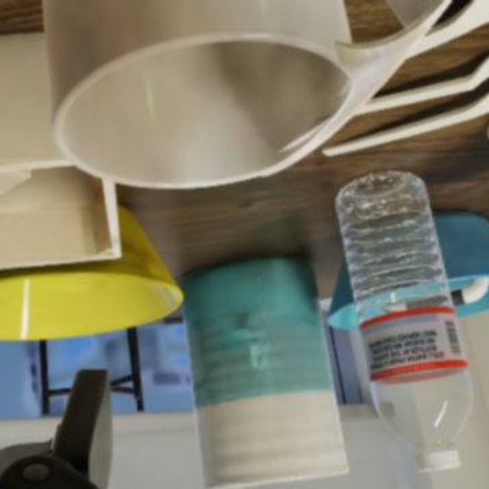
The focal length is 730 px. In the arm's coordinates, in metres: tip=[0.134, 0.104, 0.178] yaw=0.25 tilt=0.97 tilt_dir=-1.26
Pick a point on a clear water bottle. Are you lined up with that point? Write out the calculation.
Clear water bottle: at (391, 243)
Going straight down, the gripper lands: above the picture
Gap right in the picture ≈ 0.124 m
Gap up in the picture ≈ -0.280 m
Picture right, in the arm's axes = (cos(yaw), sin(yaw)) = (cos(0.25), sin(0.25)) = (0.969, 0.247)
Picture up, in the arm's axes = (-sin(yaw), cos(yaw)) = (-0.247, 0.969)
Move = gap right · picture right + gap up · picture up = 0.124 · (0.969, 0.247) + (-0.280) · (-0.247, 0.969) = (0.189, -0.241) m
Goal = tip + move = (0.134, 0.104) + (0.189, -0.241) = (0.323, -0.137) m
Length of the move = √(0.189² + (-0.241)²) = 0.306 m
Lined up (within 0.02 m)? 0.306 ≥ 0.02, so no
